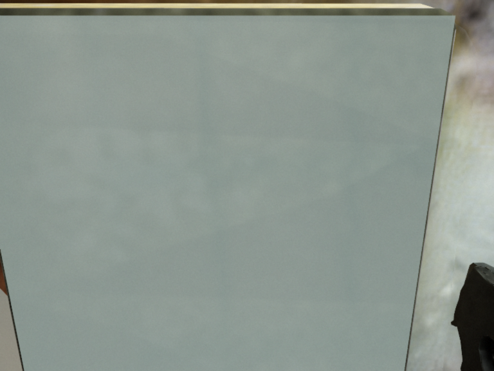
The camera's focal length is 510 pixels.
- remaining end effector advance to the spot at (73,1) (m): 0.028
- the spot at (432,357) lateral offset from jaws (m): 0.053 right
- the spot at (19,6) distance from fingertips (m): 0.062
- sideways alignment to the spot at (73,1) (m): 0.028 left
- viewer distance to the spot at (432,357) (m): 0.133
